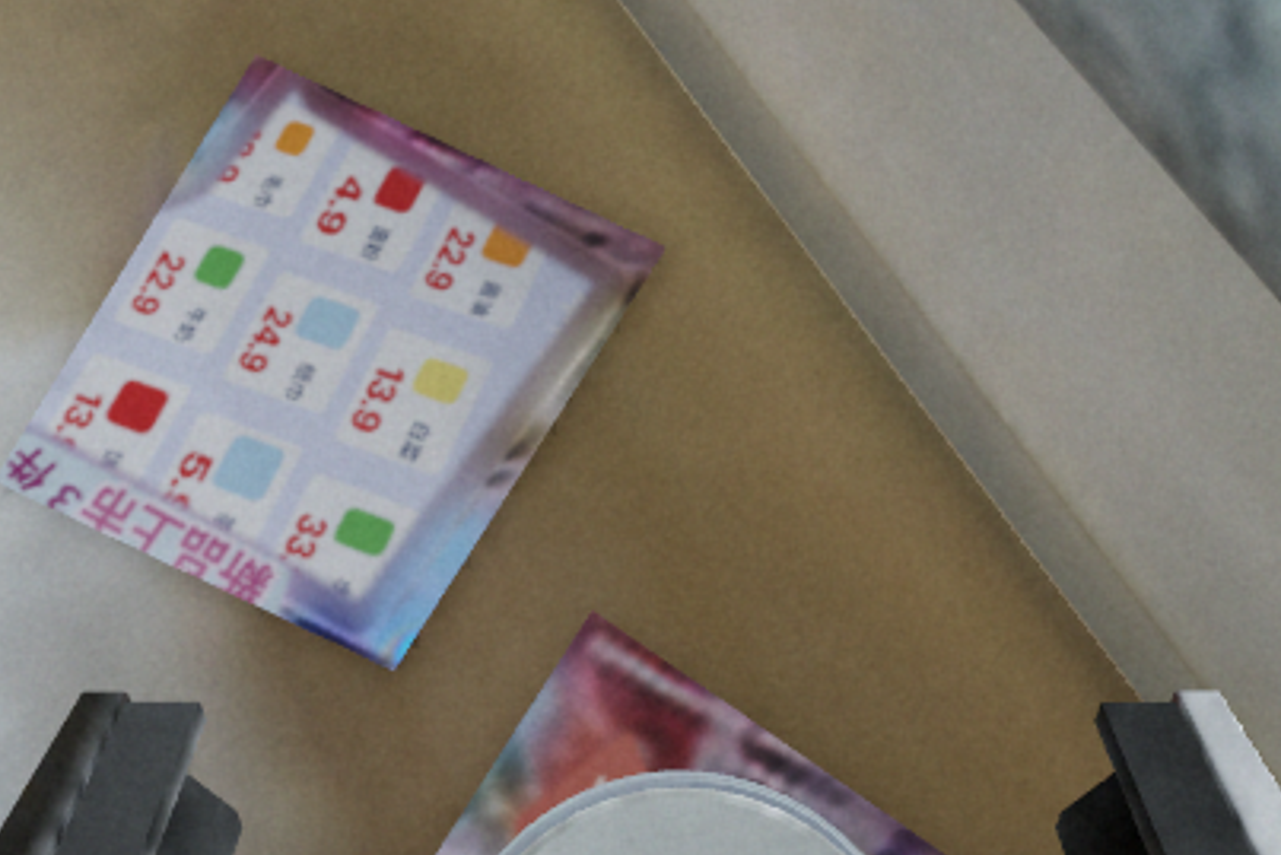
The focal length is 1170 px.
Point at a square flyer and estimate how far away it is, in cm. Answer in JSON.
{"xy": [332, 297], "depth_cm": 31.7}
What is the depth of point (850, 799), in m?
0.270
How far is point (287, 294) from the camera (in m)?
0.318
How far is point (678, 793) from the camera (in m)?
0.148
